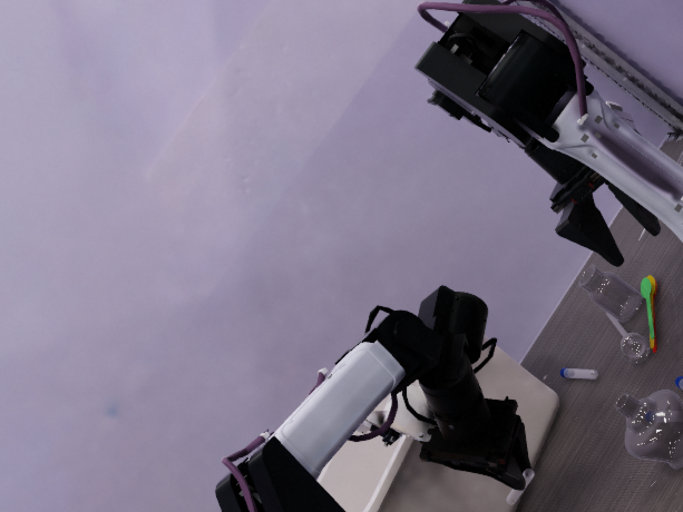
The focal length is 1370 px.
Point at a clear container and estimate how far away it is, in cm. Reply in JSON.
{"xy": [623, 297], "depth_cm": 170.7}
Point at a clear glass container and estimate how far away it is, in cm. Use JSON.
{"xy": [662, 415], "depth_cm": 136.7}
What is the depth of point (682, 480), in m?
1.377
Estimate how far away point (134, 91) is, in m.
1.824
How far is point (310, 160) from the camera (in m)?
1.894
